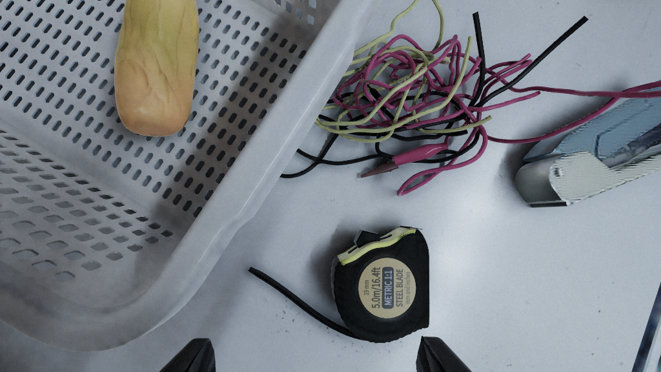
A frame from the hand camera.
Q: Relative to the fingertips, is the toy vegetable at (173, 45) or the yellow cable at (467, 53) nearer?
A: the yellow cable
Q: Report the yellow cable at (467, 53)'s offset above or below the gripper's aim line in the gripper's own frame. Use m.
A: up: 0.10 m
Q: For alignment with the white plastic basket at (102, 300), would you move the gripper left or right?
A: left
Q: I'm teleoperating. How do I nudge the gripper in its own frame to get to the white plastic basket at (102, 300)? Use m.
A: left: 0.10 m, down: 0.01 m, forward: 0.04 m
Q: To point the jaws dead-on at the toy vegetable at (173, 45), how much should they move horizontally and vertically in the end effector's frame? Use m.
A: left: 0.10 m, up: 0.10 m
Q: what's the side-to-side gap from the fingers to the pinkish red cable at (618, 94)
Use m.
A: right: 0.15 m
